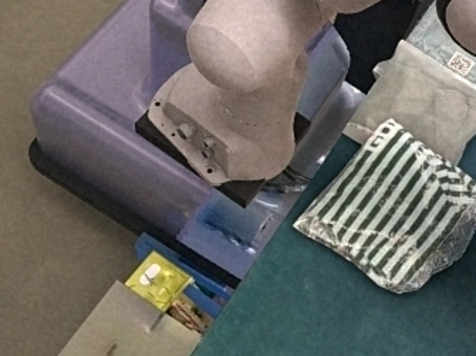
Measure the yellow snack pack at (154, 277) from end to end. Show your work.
Actual span ≈ 10.3 cm
Opposite edges: (139, 266), (178, 295)
Apparent span = √((178 − 139)² + (295 − 266)²) = 49 px
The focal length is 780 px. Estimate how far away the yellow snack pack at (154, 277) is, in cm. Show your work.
Depth = focal length × actual span / apparent span = 780 × 10.3 / 49 = 164.0 cm
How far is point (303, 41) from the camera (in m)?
0.852
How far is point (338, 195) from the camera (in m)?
1.141
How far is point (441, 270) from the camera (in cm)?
112.9
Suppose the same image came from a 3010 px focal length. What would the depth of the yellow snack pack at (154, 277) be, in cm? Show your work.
Depth = focal length × actual span / apparent span = 3010 × 10.3 / 49 = 632.7 cm
